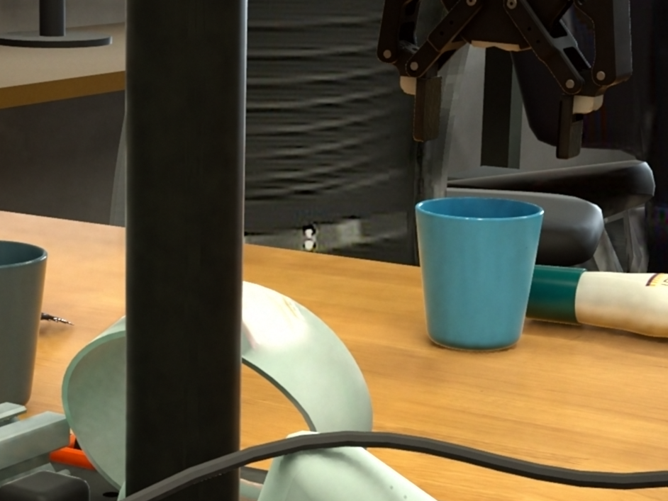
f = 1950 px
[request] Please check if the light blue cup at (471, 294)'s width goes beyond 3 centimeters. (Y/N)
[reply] Y
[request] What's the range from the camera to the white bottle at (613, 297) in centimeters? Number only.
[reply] 121.4
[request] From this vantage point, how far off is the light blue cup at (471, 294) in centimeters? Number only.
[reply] 115.8
